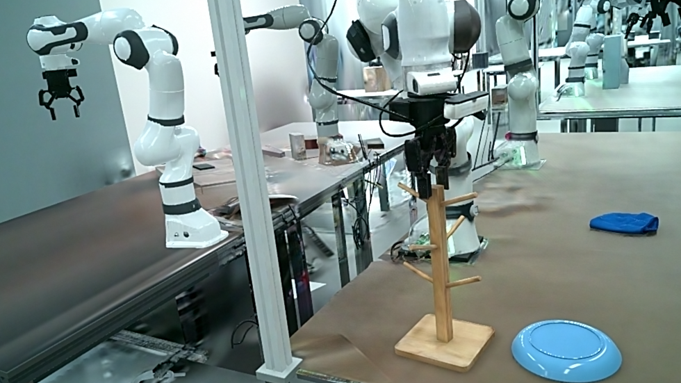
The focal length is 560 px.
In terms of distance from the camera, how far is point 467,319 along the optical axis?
1244 mm

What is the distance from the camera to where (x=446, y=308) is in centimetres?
111.9

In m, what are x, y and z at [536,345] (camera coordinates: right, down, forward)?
(0.373, 0.294, 1.069)

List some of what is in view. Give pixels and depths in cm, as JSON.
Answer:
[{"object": "light wooden mug rack", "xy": [465, 345], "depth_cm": 112.3}, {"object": "blue cloth", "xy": [627, 220], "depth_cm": 163.0}]

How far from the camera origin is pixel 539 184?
2.16m

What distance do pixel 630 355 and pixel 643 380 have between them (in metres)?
0.08

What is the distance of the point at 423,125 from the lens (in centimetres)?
100.0

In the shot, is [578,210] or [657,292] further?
[578,210]

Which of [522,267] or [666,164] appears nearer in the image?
[522,267]

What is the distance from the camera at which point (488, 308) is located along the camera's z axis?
4.207ft

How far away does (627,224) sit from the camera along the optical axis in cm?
161.2

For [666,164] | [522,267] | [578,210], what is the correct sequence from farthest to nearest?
1. [666,164]
2. [578,210]
3. [522,267]

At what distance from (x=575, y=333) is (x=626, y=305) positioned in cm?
21.8

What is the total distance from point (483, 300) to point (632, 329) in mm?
313

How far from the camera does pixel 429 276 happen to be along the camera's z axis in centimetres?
113.3

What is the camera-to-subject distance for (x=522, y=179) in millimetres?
2249

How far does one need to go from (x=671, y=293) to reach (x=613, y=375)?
376 mm

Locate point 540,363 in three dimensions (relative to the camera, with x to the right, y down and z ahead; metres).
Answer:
(0.366, 0.316, 1.026)
